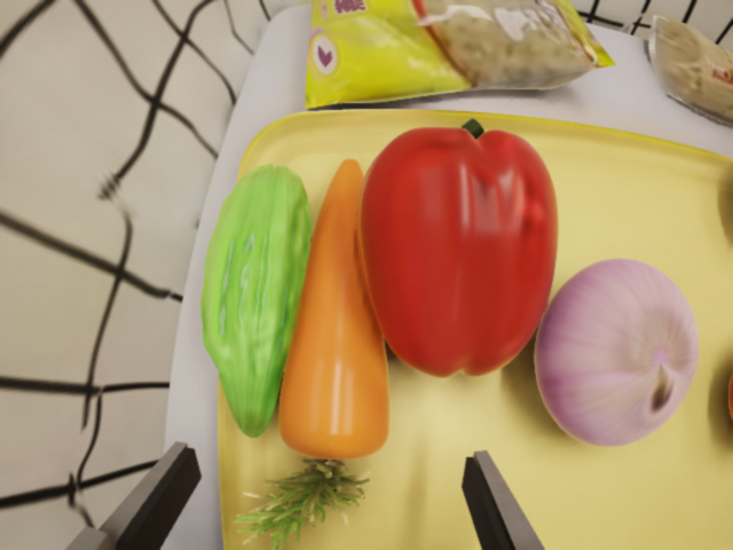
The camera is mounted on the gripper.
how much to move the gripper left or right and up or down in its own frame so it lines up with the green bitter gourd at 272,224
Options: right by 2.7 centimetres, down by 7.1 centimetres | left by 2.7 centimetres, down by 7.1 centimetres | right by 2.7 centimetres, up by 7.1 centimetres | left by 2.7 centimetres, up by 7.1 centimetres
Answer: left by 2.7 centimetres, up by 7.1 centimetres
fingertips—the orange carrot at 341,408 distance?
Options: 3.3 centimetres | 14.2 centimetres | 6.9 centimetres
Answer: 3.3 centimetres
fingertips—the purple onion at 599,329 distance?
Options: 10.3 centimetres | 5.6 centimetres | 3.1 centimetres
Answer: 10.3 centimetres
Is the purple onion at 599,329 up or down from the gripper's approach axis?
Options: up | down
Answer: up
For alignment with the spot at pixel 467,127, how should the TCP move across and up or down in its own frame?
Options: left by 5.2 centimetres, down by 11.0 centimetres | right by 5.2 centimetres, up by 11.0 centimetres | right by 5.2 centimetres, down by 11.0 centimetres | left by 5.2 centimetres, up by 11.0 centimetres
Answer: right by 5.2 centimetres, up by 11.0 centimetres
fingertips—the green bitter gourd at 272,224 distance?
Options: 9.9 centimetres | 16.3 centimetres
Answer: 9.9 centimetres
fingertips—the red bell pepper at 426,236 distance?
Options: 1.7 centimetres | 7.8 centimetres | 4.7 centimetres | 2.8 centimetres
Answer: 7.8 centimetres
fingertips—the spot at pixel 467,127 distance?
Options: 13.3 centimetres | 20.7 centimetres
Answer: 13.3 centimetres
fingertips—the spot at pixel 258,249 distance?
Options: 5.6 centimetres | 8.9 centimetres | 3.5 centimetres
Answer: 8.9 centimetres
